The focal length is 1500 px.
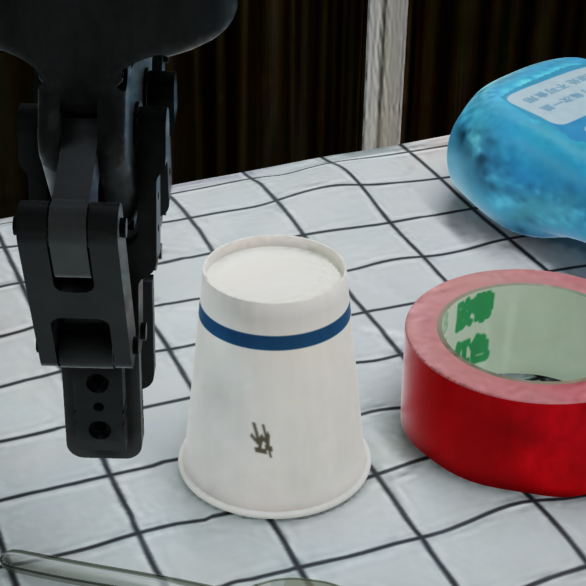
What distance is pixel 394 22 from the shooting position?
143.5 cm

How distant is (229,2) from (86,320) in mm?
92

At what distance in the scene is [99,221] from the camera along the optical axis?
35.6cm

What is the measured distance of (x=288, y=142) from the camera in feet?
4.270

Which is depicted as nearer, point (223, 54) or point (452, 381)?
point (452, 381)

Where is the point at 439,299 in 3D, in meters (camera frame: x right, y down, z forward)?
(0.058, 0.002, 0.595)

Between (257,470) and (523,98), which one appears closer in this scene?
(257,470)

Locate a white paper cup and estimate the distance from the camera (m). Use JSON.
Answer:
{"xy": [278, 420], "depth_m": 0.527}

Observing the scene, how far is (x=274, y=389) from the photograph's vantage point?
523 millimetres

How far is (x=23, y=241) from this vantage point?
1.171ft

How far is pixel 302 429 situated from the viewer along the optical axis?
1.741ft

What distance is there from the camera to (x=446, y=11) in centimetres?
142.1

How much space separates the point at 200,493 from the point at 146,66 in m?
0.187

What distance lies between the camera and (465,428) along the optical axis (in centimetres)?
54.9

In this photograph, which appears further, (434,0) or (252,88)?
(434,0)

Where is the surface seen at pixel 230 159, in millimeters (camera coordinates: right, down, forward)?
(-50, -106, 1190)

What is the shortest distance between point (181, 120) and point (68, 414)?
0.674 meters

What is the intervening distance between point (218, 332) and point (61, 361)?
13.3cm
